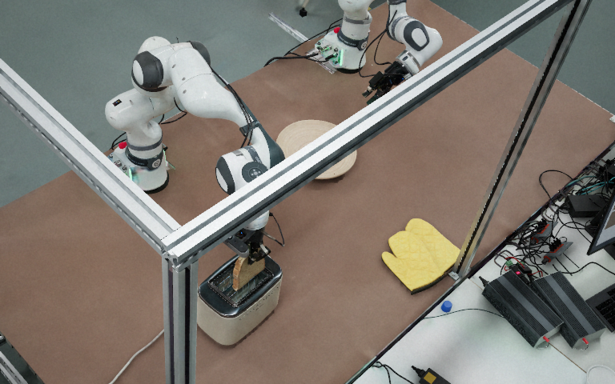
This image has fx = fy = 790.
What distance separates the black cables seen at 534,251 from the camera?
approx. 9.1 feet
What's the range from the camera to the point at 280,309?
approx. 8.1 feet
Between the point at 255,164 and the yellow oven mitt seen at 406,266, which is nearer the lens?
the point at 255,164
How do the point at 321,193 and the point at 520,70 compare, which is closer to the camera?
the point at 321,193
